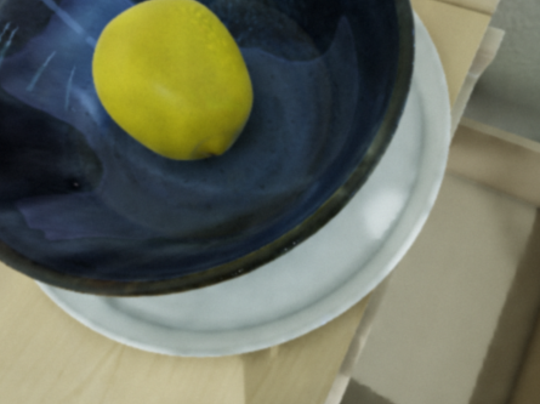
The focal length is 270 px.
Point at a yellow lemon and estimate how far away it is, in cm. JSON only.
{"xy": [198, 84], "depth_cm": 10.1}
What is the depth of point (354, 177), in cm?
7.8
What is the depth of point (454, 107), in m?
0.19
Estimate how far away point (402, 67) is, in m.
0.09
